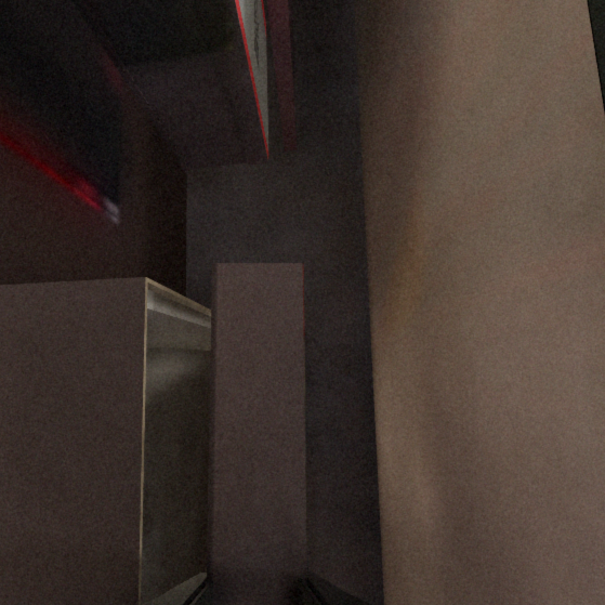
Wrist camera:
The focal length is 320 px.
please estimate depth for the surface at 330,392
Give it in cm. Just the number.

72.8

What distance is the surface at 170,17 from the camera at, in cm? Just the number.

27.8

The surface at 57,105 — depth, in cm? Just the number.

21.5

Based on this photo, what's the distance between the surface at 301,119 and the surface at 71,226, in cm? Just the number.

75.6

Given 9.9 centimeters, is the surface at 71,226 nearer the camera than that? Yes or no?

no

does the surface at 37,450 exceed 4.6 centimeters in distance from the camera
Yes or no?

yes

